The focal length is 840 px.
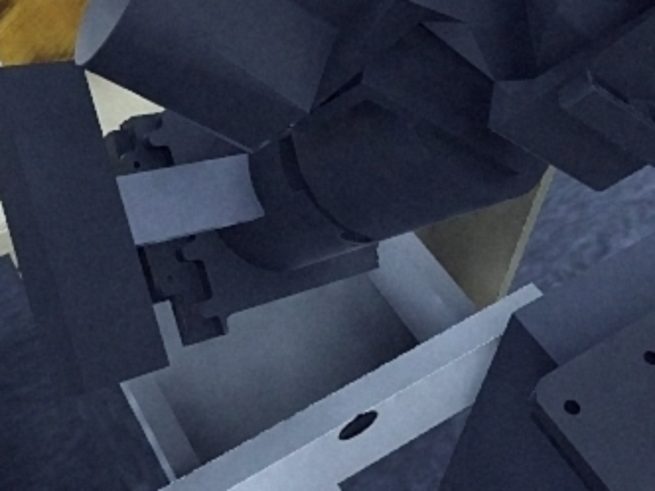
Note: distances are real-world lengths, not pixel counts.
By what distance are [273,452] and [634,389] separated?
0.15 metres

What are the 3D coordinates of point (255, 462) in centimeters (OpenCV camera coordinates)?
(-3.1, 9.2, 35.4)

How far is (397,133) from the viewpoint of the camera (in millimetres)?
206

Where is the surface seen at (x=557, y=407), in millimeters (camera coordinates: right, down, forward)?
(85, 60, 316)

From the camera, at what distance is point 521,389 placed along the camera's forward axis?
38.7cm

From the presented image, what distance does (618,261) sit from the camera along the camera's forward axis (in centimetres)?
38.1

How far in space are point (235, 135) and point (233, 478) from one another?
0.19m

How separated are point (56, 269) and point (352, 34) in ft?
0.32

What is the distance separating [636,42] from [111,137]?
17.8 centimetres

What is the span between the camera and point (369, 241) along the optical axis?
0.26m

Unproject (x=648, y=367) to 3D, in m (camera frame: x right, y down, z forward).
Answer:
(0.122, 0.047, 0.327)

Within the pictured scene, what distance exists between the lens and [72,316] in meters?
0.22

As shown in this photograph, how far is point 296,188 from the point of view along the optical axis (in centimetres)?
24.6

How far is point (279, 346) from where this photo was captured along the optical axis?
45.7 centimetres

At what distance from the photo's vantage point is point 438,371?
38.4cm

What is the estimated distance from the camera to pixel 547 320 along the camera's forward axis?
362 mm
